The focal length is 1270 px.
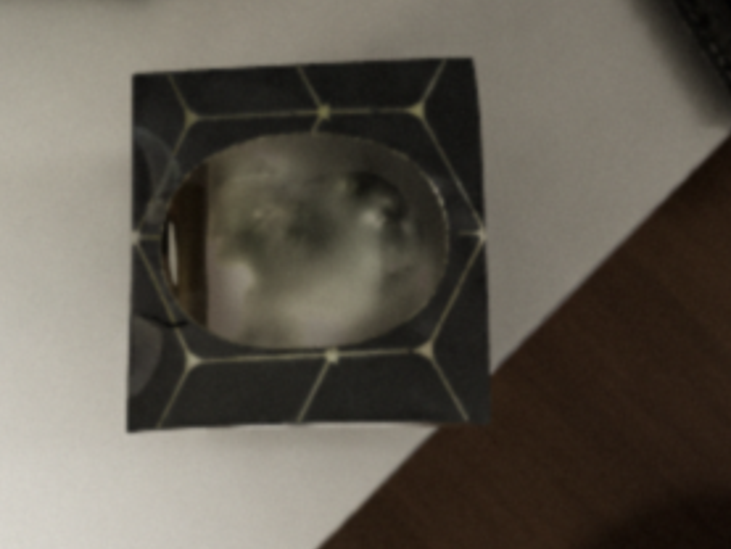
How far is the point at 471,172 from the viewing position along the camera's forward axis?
390 mm

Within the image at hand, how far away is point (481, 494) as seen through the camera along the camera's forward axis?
4.058ft

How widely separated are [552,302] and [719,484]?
0.778m

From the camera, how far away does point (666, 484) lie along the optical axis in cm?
122.5

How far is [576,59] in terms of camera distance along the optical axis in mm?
524

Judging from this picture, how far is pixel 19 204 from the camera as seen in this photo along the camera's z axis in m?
0.534

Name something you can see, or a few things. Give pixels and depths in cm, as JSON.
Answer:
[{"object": "dark tissue box", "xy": [381, 275], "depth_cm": 41.3}]

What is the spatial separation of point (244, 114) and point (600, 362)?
2.948 feet

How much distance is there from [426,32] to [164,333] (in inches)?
8.02

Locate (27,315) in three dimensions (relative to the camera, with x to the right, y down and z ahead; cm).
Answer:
(-14.0, 1.7, 52.8)

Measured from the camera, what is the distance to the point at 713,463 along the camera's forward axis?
1224 mm

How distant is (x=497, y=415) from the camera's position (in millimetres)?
1244

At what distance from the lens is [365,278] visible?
412 millimetres

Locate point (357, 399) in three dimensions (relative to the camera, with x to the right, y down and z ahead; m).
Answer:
(-0.002, 0.037, 0.383)
